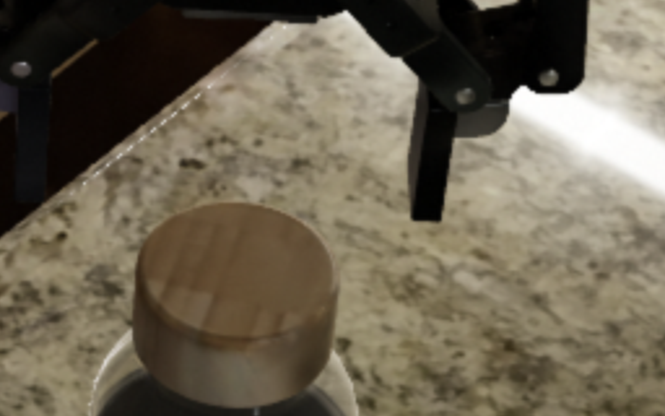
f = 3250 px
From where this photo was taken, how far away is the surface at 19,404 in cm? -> About 105.2 centimetres
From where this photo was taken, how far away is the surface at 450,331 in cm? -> About 109.3 centimetres
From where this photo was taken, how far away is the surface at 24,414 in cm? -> About 104.9 centimetres
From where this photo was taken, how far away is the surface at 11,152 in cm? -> About 171.1 centimetres
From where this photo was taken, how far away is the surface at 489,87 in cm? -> About 72.5 centimetres
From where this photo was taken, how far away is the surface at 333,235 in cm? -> About 112.1 centimetres
